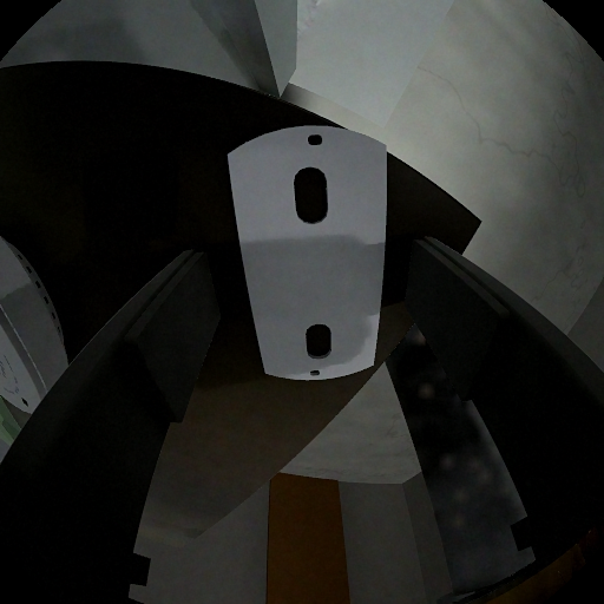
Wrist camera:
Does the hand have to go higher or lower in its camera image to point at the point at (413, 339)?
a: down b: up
a
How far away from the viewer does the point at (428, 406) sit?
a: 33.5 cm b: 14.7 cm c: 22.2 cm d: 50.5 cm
a
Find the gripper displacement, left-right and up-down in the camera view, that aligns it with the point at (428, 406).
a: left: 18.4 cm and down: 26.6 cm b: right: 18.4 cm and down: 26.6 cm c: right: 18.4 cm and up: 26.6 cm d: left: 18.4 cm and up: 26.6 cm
b
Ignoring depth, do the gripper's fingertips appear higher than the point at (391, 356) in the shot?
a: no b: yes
b
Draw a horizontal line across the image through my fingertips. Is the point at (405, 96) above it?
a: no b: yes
b
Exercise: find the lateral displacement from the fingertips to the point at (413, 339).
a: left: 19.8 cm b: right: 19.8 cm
b
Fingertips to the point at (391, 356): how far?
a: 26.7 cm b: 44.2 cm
b
